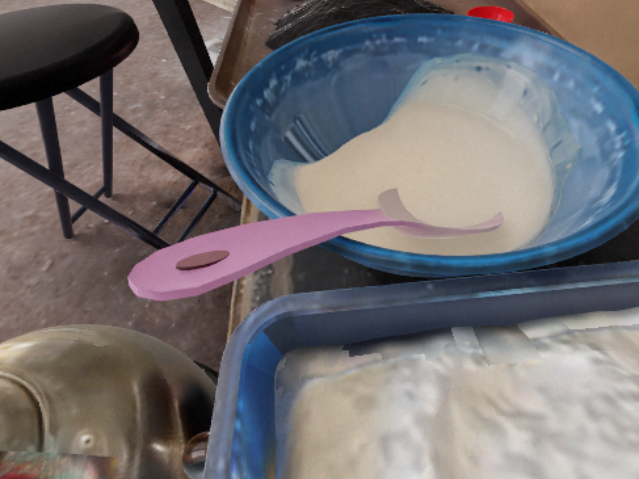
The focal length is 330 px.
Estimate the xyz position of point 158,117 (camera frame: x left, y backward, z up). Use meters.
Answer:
(0.483, -1.069, 0.383)

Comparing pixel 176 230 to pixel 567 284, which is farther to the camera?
pixel 176 230

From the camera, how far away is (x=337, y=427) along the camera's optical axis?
0.350ft

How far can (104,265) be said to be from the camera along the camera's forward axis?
0.732 meters

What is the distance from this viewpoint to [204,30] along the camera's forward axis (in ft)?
4.778

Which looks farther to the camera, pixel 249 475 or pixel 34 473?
pixel 34 473

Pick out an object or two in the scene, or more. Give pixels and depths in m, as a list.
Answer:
- pink plastic spoon (200, 274): 0.071 m

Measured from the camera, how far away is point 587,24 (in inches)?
10.06

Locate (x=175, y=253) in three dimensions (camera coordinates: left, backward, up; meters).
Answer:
(0.031, -0.078, -0.003)

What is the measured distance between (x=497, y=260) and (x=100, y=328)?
0.286m

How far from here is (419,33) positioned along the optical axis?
7.94 inches

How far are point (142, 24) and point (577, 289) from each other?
195.1 centimetres

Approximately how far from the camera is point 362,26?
201 mm

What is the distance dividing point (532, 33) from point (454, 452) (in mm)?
214

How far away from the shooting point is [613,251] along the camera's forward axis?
158mm

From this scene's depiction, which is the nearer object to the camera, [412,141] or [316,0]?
[412,141]

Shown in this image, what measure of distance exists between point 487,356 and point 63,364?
0.249 m

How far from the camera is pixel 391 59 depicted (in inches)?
8.35
